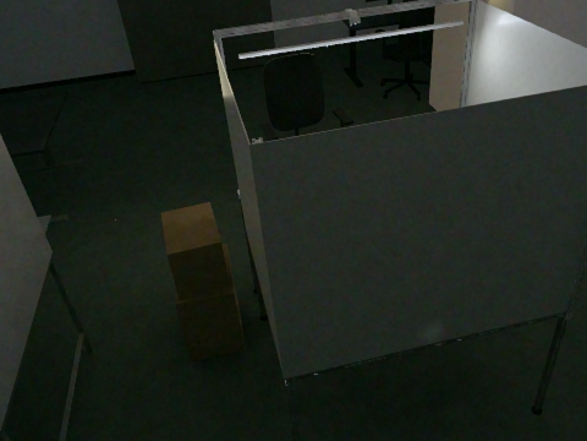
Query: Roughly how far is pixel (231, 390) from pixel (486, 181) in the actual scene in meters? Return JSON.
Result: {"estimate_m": 1.86}
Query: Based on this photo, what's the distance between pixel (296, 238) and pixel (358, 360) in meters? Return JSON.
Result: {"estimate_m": 0.69}
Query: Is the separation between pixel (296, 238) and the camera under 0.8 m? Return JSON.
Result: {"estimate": false}
